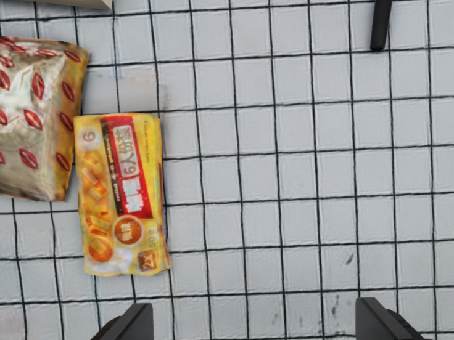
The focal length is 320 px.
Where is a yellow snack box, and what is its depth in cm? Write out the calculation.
Position in the image: (108, 183)
Endpoints: (114, 113), (127, 274)
Span in pixels = √((127 - 114)² + (274 - 113)²) = 162 px
Actual span ≈ 15.4 cm
Distance = focal length × actual span / span in pixels = 320 × 15.4 / 162 = 30.4 cm
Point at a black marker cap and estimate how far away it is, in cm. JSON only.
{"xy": [383, 21], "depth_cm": 29.9}
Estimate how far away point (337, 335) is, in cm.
33.1
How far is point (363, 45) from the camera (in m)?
0.316
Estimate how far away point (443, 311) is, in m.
0.329
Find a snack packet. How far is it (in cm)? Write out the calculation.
Position in the image: (24, 121)
Endpoints: (14, 198), (39, 38)
Span in pixels = √((39 - 14)² + (198 - 38)²) = 162 px
Actual span ≈ 15.5 cm
Distance = focal length × actual span / span in pixels = 320 × 15.5 / 162 = 30.6 cm
